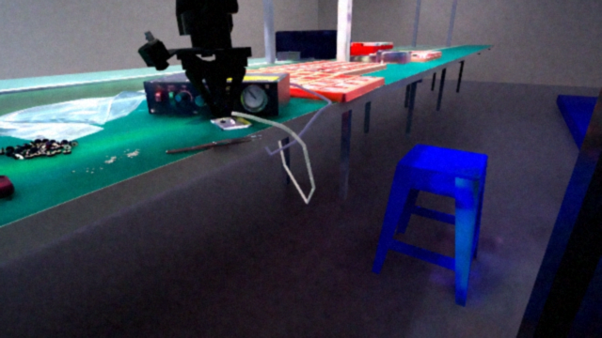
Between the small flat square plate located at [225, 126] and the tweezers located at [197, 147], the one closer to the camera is the tweezers.
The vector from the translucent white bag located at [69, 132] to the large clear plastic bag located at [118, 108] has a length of 3 inches.
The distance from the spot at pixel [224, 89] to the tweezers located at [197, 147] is 6 inches.
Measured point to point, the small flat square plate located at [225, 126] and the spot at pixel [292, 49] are 72 inches apart.
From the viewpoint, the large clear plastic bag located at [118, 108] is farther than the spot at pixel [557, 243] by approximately 12 inches.
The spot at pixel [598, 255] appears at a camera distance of 6 inches.
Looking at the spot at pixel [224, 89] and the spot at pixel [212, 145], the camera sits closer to the spot at pixel [212, 145].
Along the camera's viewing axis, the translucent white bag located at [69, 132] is 18 inches out.
